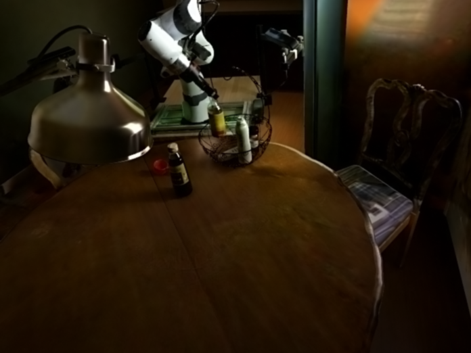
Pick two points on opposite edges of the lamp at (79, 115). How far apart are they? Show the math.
Real span ≈ 20.0 cm
Edges: (44, 47), (104, 164)
Span in pixels = √((104 - 44)² + (164 - 47)²) = 131 px
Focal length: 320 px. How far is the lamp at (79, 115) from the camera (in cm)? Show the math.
Depth = focal length · real span / span in pixels = 320 · 20.0 / 131 = 48.9 cm
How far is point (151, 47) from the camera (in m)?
1.02
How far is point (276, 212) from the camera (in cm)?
107.0
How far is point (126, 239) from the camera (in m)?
1.02
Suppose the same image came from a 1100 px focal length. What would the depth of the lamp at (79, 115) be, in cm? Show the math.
Depth = focal length · real span / span in pixels = 1100 · 20.0 / 131 = 167.9 cm
